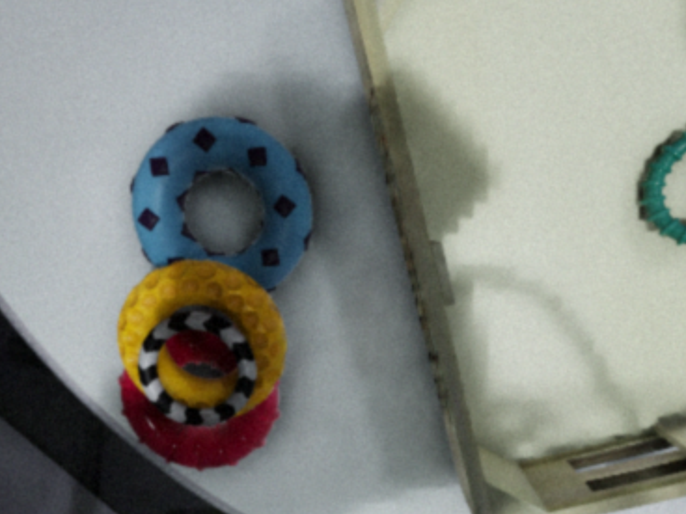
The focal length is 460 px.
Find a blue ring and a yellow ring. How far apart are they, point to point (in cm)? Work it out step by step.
Blue ring: at (213, 136), depth: about 22.7 cm
Yellow ring: at (181, 282), depth: about 22.3 cm
Difference across the image: about 7.4 cm
Depth difference = 22.7 - 22.3 = 0.4 cm
Total distance = sqrt(difference across the image^2 + depth difference^2) = sqrt(7.4^2 + 0.4^2) = 7.4 cm
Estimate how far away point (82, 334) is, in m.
0.284
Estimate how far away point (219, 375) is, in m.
0.288
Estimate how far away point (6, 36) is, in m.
0.245
